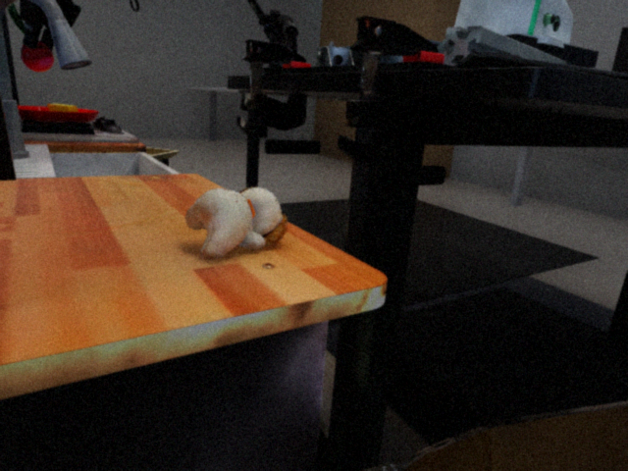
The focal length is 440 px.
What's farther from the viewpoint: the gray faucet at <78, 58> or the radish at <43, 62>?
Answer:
The radish
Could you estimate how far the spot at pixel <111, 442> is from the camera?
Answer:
9.6 inches
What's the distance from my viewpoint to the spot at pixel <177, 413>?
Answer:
10.3 inches
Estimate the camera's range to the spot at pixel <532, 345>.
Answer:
40.8 inches
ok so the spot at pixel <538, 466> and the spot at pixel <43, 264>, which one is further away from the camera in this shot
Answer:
The spot at pixel <538, 466>
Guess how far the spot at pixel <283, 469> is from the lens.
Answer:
12.7 inches
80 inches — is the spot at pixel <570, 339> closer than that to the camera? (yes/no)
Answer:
Yes
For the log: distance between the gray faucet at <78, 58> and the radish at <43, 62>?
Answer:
13.0 inches
